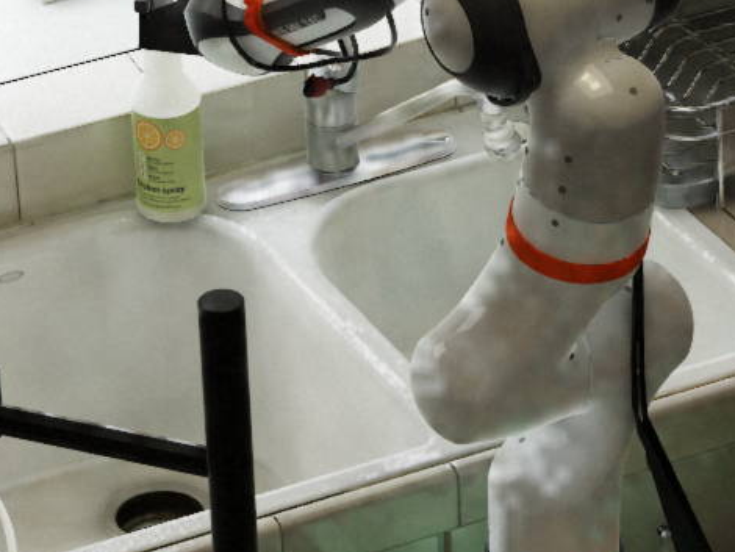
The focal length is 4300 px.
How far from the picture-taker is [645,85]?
10.887 ft

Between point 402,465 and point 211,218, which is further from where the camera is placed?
point 211,218

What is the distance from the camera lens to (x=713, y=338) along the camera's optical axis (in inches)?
159.27

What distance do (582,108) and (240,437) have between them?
0.374 meters

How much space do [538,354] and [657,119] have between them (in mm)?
230

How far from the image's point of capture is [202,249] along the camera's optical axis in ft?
13.501

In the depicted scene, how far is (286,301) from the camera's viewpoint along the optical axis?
4008 millimetres

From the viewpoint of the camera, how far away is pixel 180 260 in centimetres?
412.9

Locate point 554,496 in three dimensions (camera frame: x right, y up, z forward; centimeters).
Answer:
(15.4, -18.2, 353.6)

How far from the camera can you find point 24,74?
4.183 meters

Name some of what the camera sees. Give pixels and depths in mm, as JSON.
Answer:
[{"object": "faucet", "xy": [324, 116], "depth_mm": 4120}, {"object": "spray bottle", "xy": [169, 147], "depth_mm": 4058}]

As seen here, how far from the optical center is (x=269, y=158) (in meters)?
4.211

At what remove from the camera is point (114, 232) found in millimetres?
4117

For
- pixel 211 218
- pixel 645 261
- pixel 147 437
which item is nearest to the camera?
pixel 147 437

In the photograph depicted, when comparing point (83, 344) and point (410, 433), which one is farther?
point (83, 344)

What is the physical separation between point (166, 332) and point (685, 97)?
55.4 cm

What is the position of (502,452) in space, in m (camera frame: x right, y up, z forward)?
(0.113, -0.147, 3.584)

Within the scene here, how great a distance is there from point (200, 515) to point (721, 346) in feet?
2.023
